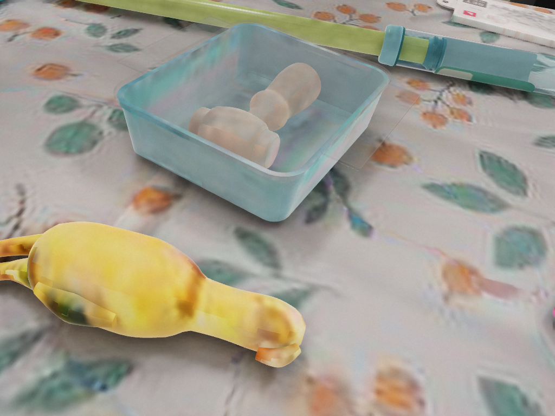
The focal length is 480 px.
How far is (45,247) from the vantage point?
19.1cm

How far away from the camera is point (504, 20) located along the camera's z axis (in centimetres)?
48.9

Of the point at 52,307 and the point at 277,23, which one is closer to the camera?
the point at 52,307

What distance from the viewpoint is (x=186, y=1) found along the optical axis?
40.5 centimetres

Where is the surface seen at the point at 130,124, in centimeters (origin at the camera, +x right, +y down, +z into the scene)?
(-8.1, -4.6, 26.6)

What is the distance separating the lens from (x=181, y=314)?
18.9 centimetres

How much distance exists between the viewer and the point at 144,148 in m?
0.27

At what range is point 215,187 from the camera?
0.26m

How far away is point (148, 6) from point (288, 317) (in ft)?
1.07

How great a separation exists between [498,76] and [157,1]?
0.942ft

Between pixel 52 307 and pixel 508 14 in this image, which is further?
pixel 508 14

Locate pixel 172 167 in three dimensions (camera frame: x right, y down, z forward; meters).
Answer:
(-0.059, -0.023, 0.271)

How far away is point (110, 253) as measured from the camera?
18.7cm

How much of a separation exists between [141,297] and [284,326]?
0.06 metres

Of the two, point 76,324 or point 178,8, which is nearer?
point 76,324

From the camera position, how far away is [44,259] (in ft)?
0.62

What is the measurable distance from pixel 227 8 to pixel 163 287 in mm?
292
